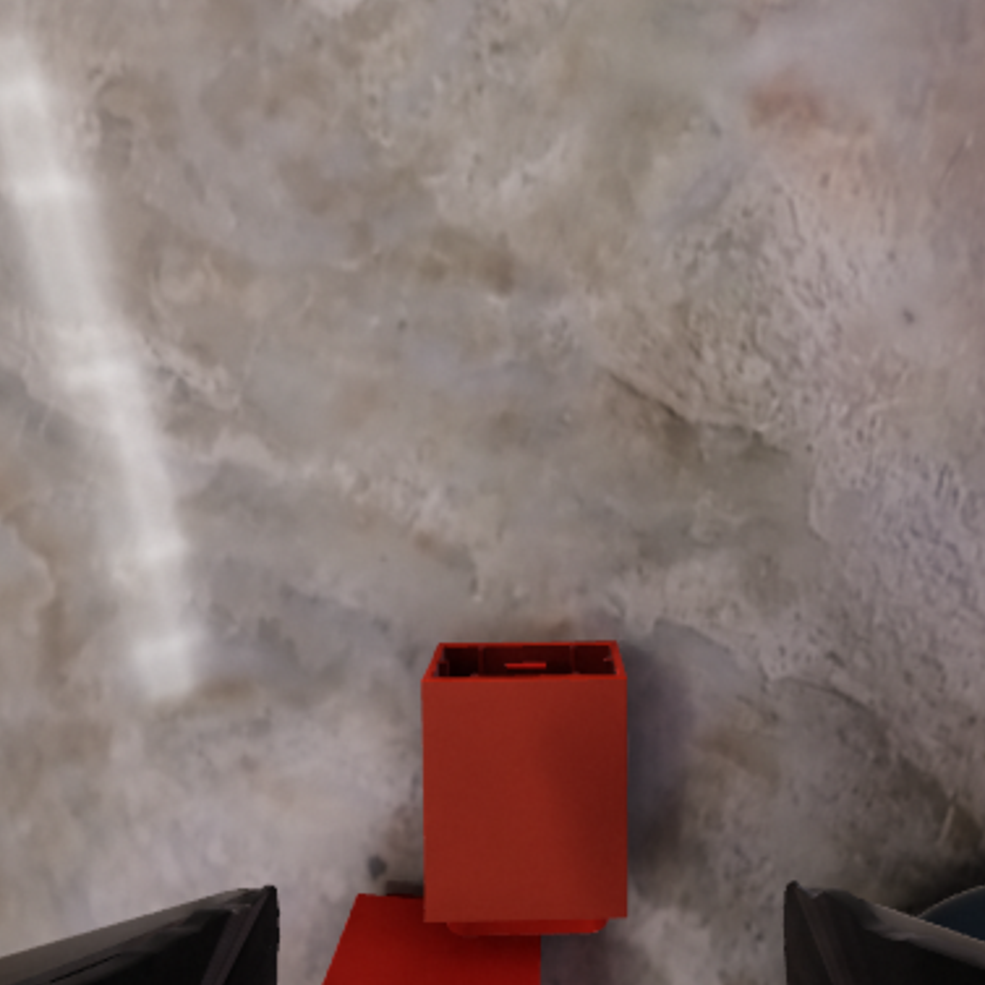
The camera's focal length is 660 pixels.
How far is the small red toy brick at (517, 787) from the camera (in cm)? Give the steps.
Actual size ≈ 3.1 cm
Edge pixels: (423, 787), (627, 787)
Size in pixels = 627 - 423 = 204 px
Depth = focal length * actual size / size in pixels = 660 * 3.1 / 204 = 10.0 cm
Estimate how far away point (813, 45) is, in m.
0.115
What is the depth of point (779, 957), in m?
0.121
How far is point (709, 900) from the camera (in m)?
0.120
